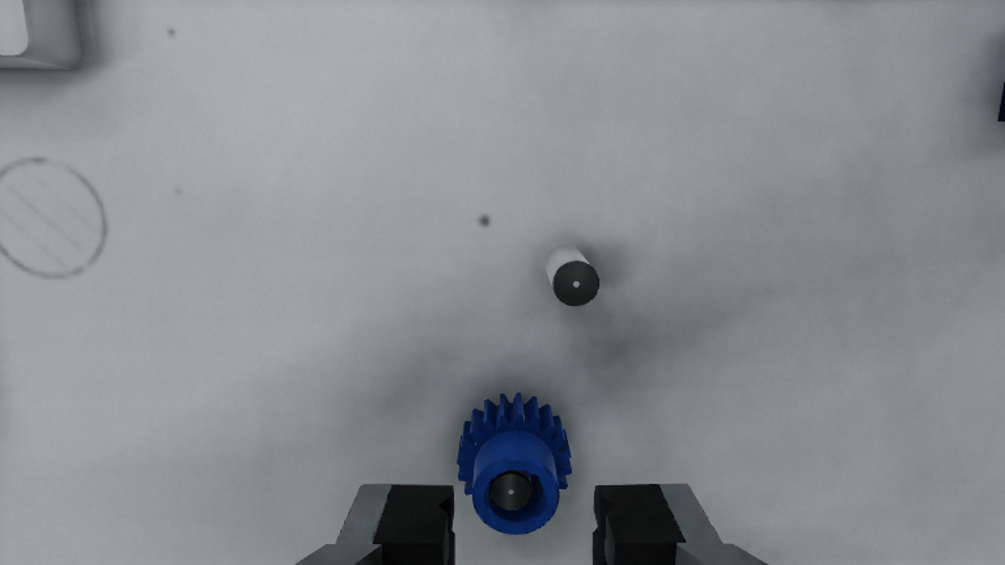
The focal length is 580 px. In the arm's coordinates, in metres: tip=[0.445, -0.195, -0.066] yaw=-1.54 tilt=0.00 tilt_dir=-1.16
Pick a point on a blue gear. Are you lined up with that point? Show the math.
Blue gear: at (488, 444)
Where the gripper would land: (522, 494)
Gap right in the picture: about -0.006 m
Gap up in the picture: about 0.007 m
Picture right, in the arm's axes = (cos(yaw), sin(yaw)) = (cos(-1.54), sin(-1.54)) = (0.031, -1.000)
Picture up, in the arm's axes = (-sin(yaw), cos(yaw)) = (1.000, 0.031)
Move = gap right * picture right + gap up * picture up = -0.006 * (0.031, -1.000) + 0.007 * (1.000, 0.031) = (0.007, 0.006) m
Goal = tip + move = (0.445, -0.195) + (0.007, 0.006) = (0.452, -0.189) m
Distance to move = sqrt(0.007^2 + 0.006^2) = 0.009 m
Lined up (within 0.02 m)? 0.009 < 0.02, so yes
